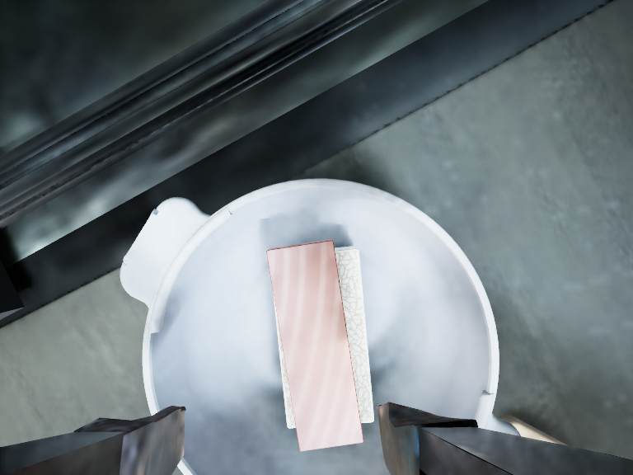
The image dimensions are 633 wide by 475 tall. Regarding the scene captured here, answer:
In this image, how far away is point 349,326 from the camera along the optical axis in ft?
0.468

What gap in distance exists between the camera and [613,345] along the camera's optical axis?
168 mm

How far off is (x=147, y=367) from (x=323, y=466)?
0.278 feet

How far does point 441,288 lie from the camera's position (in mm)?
147

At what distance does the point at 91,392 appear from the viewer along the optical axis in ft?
0.584

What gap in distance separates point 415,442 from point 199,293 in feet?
0.345

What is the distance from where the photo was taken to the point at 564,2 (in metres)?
0.166

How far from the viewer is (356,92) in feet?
0.561

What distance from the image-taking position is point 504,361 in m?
0.170

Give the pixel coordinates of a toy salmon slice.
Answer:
[320, 382]

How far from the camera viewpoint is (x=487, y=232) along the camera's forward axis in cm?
16.9

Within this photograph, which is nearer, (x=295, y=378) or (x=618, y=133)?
(x=295, y=378)

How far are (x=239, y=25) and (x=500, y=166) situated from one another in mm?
133

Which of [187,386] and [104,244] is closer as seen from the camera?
[187,386]

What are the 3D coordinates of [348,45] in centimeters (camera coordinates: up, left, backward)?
(9.2, -1.5, -17.1)

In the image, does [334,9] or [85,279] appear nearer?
[334,9]

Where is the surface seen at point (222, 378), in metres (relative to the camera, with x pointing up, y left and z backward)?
(-0.063, 0.042, -0.159)

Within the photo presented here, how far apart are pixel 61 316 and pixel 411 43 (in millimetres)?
215
